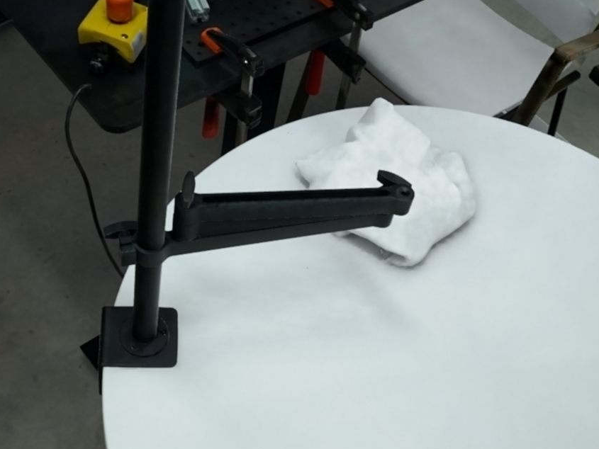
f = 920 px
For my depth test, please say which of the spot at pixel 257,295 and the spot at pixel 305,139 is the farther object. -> The spot at pixel 305,139
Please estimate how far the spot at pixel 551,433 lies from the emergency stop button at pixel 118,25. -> 0.74 metres
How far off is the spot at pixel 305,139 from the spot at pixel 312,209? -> 0.39 metres
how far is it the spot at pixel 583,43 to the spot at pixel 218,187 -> 0.90 metres
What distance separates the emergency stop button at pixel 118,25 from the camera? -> 1.18 metres
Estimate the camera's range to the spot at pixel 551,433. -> 1.08 metres
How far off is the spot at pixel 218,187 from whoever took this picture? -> 1.22 metres
